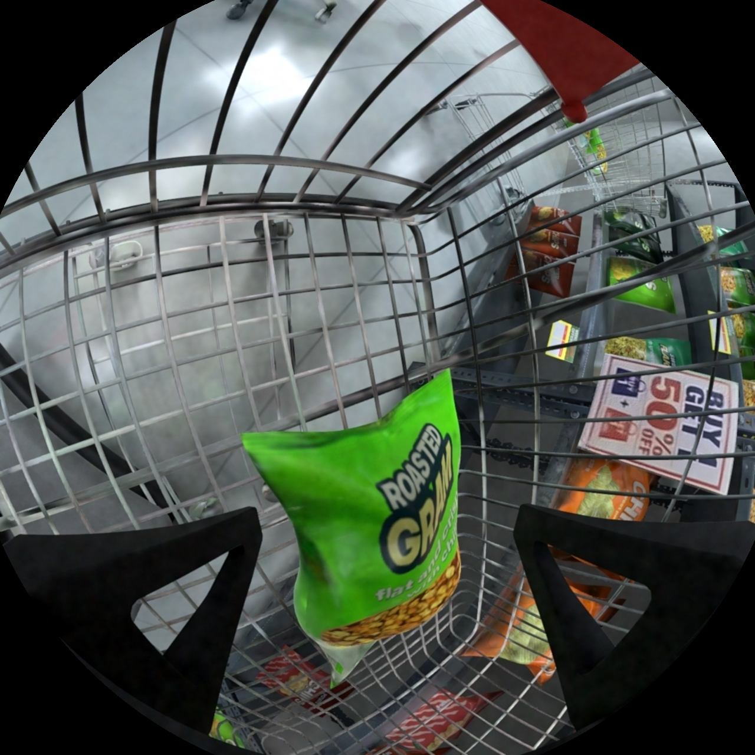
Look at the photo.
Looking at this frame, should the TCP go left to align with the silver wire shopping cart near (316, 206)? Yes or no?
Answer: Yes.
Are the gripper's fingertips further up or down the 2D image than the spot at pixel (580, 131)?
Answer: The gripper's fingertips are further down in the 2D image.
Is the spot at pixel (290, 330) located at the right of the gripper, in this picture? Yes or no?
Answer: No.
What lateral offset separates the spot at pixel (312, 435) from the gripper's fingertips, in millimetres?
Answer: Just about 29 millimetres to the left.
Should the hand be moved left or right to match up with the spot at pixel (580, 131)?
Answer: Confirmed: right.
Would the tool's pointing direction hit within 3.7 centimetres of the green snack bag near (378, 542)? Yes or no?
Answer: Yes.
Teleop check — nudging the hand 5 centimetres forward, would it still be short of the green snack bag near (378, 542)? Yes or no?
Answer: No.
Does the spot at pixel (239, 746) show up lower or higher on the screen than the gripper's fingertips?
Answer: In the picture, the spot at pixel (239, 746) appears lower than the gripper's fingertips.
